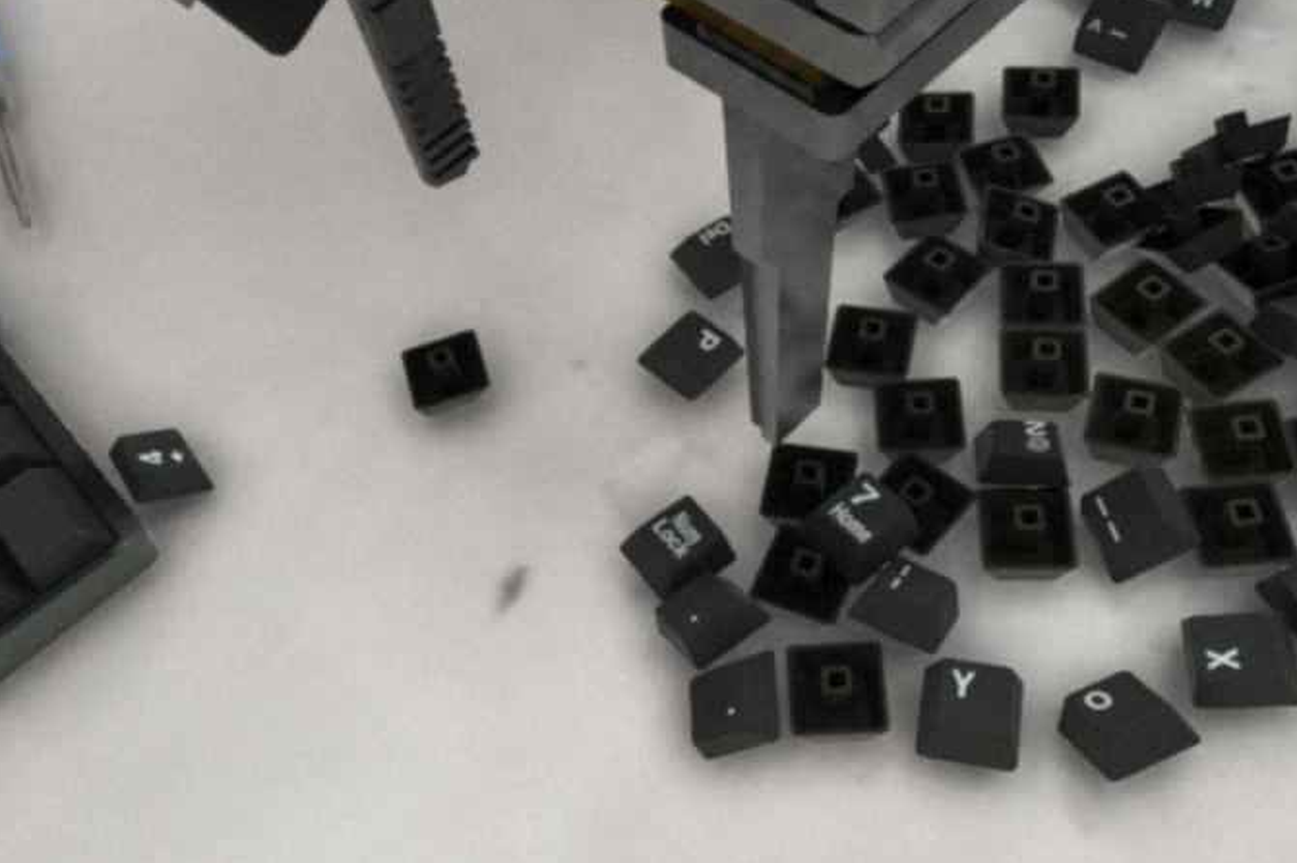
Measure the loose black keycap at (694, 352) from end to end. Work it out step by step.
True span ≈ 1.7 cm
Opposite edges: (664, 383), (720, 328)
Span in the image = sqrt((720 - 664)^2 + (383 - 328)^2) = 78 px
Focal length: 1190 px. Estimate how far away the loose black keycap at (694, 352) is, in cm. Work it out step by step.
Depth = focal length * true span / span in the image = 1190 * 1.7 / 78 = 25.9 cm
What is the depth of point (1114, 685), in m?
0.219
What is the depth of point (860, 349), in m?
0.263
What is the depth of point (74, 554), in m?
0.256
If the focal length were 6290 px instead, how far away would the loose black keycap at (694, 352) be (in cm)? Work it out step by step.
Depth = focal length * true span / span in the image = 6290 * 1.7 / 78 = 137.1 cm
